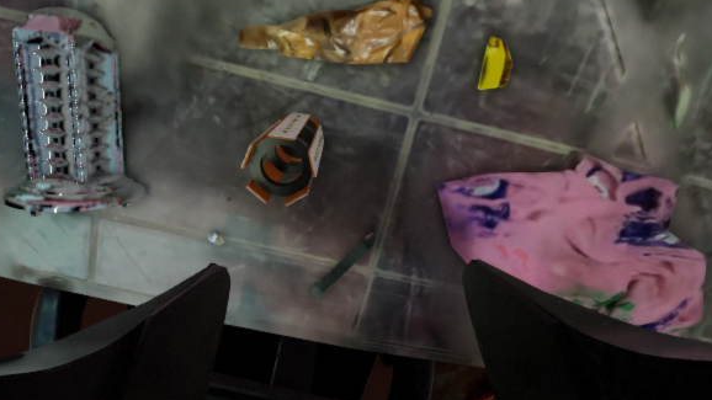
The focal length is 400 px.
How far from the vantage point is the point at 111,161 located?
30.3 centimetres

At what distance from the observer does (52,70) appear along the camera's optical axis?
0.260 m

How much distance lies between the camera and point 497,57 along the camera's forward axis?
293 mm

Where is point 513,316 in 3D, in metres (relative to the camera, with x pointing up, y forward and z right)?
(-0.031, 0.107, 0.041)

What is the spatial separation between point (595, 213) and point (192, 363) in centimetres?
30.4

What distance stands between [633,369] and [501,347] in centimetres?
5.1

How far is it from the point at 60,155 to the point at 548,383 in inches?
12.72

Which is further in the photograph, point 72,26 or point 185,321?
point 72,26

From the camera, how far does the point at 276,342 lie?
0.752m

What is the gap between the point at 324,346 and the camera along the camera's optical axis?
75.0cm

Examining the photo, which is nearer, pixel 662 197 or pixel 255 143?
pixel 255 143

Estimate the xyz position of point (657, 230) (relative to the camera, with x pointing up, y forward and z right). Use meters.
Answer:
(-0.023, 0.315, 0.231)

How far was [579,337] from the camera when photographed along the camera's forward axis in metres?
0.081

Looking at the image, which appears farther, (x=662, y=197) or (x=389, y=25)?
(x=662, y=197)

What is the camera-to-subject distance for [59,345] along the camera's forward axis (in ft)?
0.257

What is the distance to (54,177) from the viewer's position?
0.280 meters

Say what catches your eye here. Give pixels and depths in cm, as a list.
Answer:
- mottled ribbed cylinder (86,41): 26.4 cm
- crumpled golden-brown wad (400,16): 27.5 cm

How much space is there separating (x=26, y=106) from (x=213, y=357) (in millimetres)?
250
